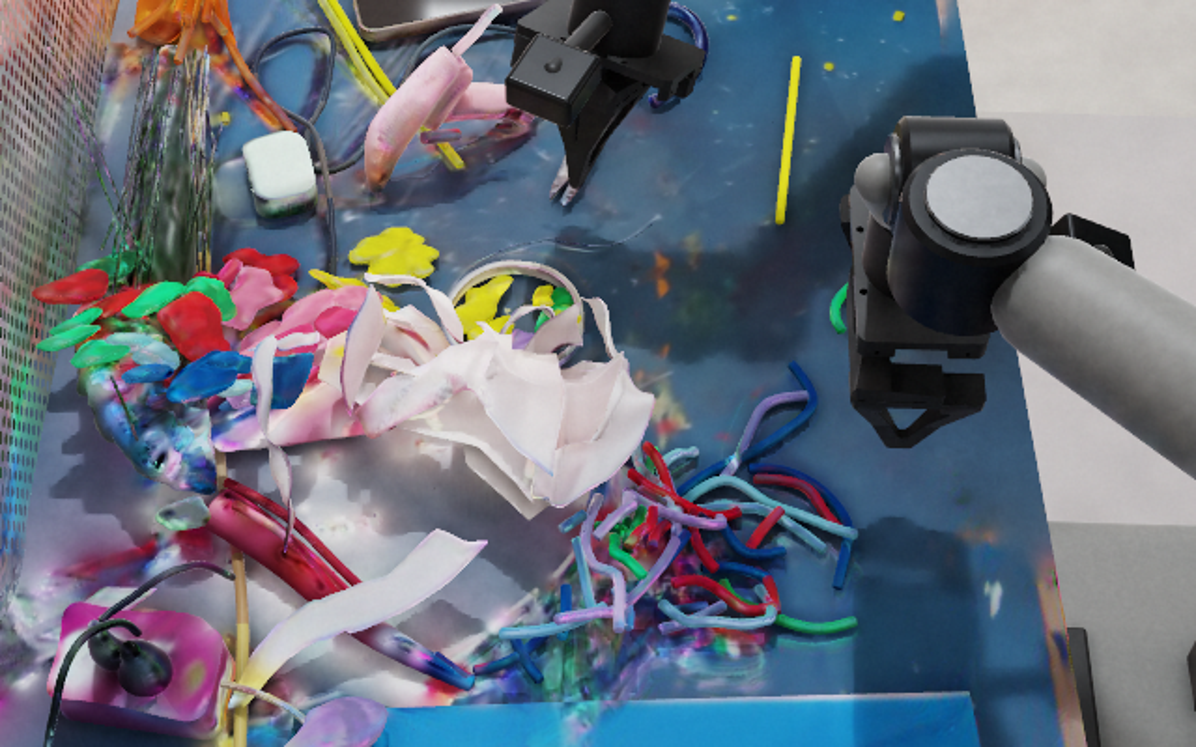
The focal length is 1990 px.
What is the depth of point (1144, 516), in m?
2.186
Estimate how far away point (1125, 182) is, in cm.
247.0
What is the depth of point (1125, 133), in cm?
251.8
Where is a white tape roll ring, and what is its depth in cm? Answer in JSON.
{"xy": [514, 269], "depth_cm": 129.5}
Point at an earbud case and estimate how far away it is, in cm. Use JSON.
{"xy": [288, 195], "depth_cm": 131.1}
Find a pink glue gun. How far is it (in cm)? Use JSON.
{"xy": [447, 103], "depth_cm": 129.9}
